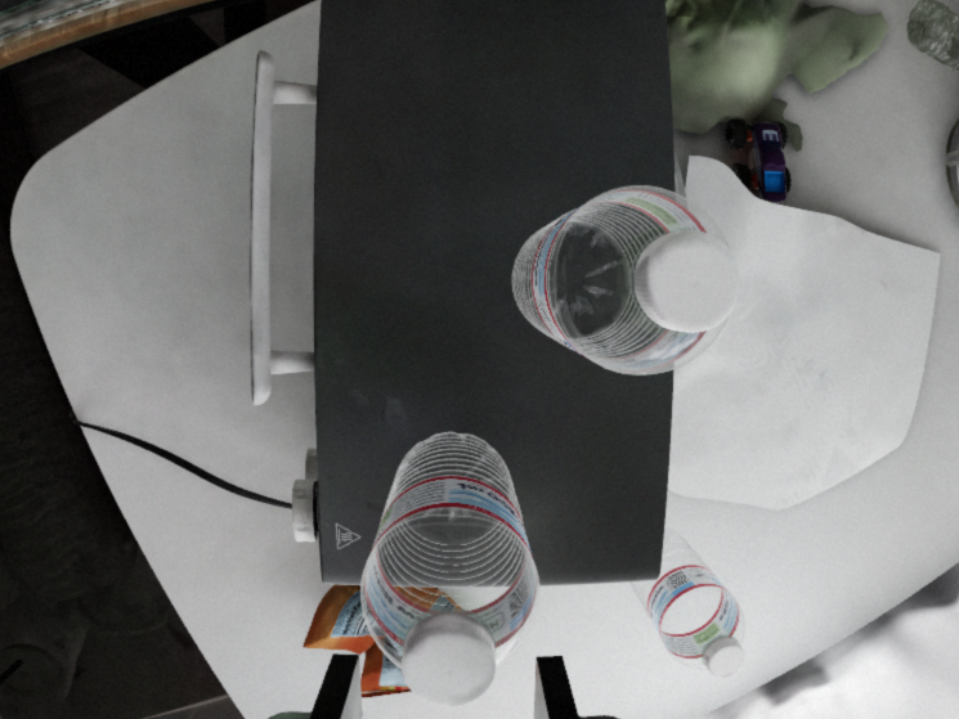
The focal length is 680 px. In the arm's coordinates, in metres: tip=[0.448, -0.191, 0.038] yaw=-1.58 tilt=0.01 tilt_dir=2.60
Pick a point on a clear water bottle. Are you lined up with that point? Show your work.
Clear water bottle: at (475, 526)
Going straight down, the gripper lands at: (447, 673)
Gap right in the picture ≈ 0.008 m
Gap up in the picture ≈ 0.029 m
Picture right, in the arm's axes = (cos(yaw), sin(yaw)) = (cos(-1.58), sin(-1.58)) = (-0.009, -1.000)
Picture up, in the arm's axes = (-sin(yaw), cos(yaw)) = (1.000, -0.009)
Move = gap right * picture right + gap up * picture up = 0.008 * (-0.009, -1.000) + 0.029 * (1.000, -0.009) = (0.029, -0.008) m
Target = tip + move = (0.448, -0.191) + (0.029, -0.008) = (0.477, -0.199) m
Length of the move = sqrt(0.029^2 + (-0.008)^2) = 0.030 m
Lined up (within 0.02 m)? 0.030 >= 0.02, so no
